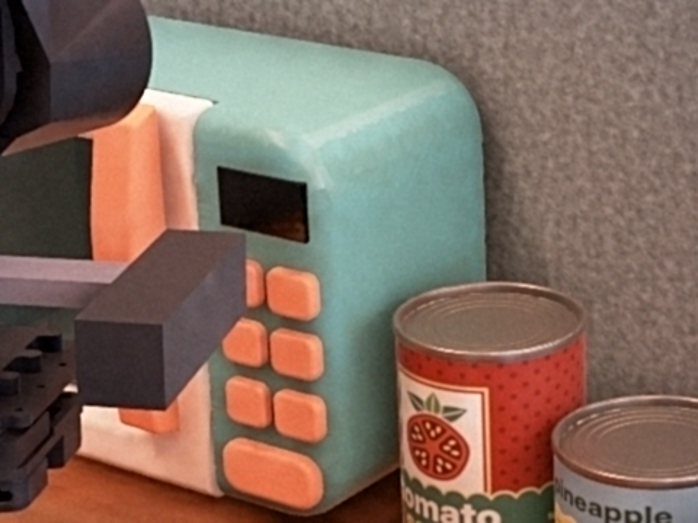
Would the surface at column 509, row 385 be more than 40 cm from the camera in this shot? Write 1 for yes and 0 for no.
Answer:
1
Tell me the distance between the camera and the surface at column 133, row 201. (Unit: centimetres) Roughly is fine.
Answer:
87 cm
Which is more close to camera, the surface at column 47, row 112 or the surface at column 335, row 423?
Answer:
the surface at column 47, row 112
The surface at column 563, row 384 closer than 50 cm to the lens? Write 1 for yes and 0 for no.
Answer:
0
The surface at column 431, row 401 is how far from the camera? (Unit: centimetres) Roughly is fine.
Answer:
84 cm
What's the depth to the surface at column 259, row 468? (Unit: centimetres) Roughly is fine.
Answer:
89 cm
